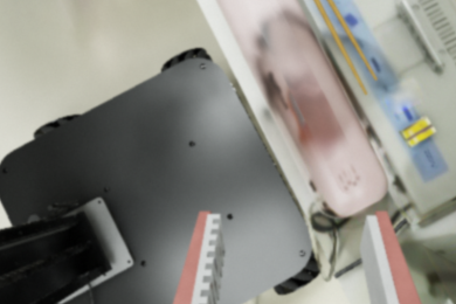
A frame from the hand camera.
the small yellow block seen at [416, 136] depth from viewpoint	447mm
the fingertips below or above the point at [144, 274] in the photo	above
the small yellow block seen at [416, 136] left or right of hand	right
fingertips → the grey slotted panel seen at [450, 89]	397mm
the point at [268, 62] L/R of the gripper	left
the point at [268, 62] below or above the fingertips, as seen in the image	above
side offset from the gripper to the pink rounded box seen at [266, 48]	18mm to the left
